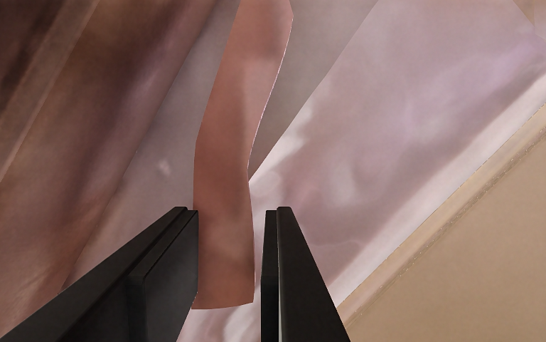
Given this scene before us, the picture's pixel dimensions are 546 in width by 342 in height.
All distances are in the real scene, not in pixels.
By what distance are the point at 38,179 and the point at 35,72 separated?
38 mm

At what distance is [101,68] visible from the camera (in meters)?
0.123

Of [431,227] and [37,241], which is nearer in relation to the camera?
[37,241]

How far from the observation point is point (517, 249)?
14.8cm

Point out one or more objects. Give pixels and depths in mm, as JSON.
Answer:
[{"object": "reddish-brown strip", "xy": [217, 267], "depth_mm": 94}]

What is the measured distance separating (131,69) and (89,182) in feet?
0.173

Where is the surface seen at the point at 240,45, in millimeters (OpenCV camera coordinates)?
(-9, -34, 92)

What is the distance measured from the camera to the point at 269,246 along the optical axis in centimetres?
6.8

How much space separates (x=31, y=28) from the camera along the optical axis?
0.109 metres

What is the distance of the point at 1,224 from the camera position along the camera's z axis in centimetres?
11.4

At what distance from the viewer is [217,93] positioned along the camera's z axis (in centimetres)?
9.3

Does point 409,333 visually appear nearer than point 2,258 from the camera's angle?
No

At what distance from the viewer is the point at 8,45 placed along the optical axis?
0.358ft

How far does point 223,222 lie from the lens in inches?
3.72

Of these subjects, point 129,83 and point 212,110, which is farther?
point 129,83

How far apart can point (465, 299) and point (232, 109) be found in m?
0.133

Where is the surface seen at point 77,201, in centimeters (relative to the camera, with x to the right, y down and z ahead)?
(-8.5, 1.3, 14.7)

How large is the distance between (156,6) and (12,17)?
0.049 metres
